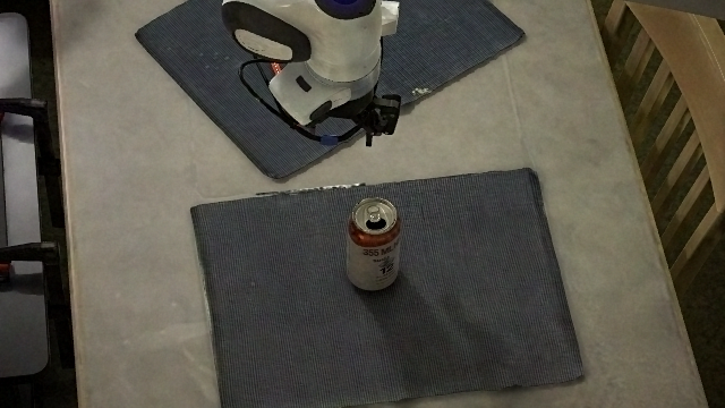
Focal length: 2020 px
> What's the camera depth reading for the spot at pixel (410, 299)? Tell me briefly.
Around 2.53 m.
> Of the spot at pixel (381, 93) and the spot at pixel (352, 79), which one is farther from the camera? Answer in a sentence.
The spot at pixel (381, 93) is deeper.
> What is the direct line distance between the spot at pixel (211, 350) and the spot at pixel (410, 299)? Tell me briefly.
Straight line: 0.26 m.
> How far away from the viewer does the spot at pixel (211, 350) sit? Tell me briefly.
Depth: 2.48 m.
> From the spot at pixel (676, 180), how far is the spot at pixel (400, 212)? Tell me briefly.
About 0.40 m.
